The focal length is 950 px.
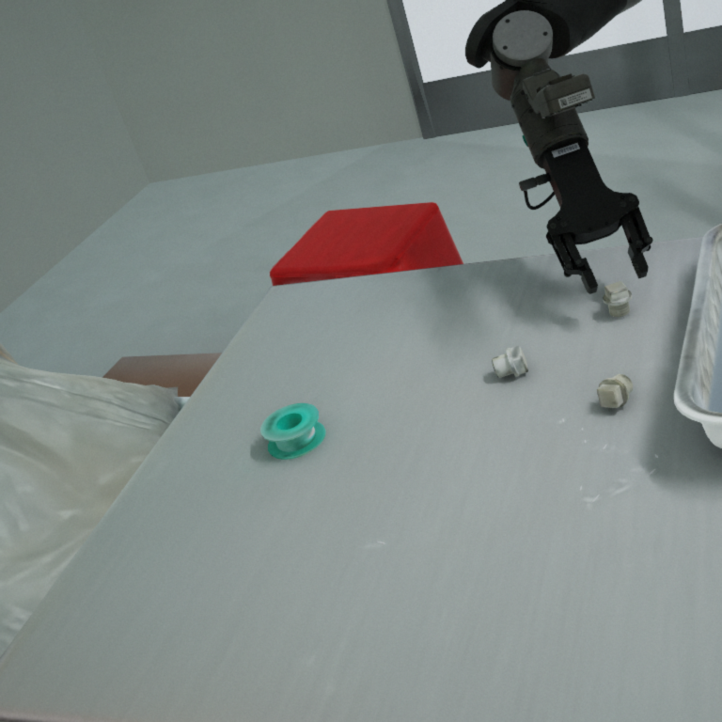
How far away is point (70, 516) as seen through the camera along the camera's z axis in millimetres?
1064

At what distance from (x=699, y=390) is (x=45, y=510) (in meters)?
0.70

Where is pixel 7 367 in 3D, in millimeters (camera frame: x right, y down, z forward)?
(-478, 8, 1287)

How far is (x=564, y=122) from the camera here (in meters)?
0.94

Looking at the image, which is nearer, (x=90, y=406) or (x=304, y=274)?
(x=90, y=406)

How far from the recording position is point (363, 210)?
5.842 ft

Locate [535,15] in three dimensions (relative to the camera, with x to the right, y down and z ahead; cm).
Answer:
(17.6, -35.0, 96.1)

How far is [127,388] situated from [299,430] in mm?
572

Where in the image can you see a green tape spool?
(298, 436)

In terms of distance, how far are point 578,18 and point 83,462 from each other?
753 millimetres

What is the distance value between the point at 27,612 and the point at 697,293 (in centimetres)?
69.4

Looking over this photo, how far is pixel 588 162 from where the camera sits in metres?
0.93

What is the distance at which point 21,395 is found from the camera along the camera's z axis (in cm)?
119.4

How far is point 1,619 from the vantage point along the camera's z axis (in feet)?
2.96

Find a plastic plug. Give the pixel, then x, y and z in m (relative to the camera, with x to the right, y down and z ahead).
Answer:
(619, 304), at (0.246, -0.054, 0.903)

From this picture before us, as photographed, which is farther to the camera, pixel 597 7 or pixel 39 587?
pixel 597 7

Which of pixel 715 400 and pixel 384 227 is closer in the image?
pixel 715 400

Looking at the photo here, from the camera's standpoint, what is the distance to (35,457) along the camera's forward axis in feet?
3.59

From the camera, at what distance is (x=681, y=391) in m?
0.71
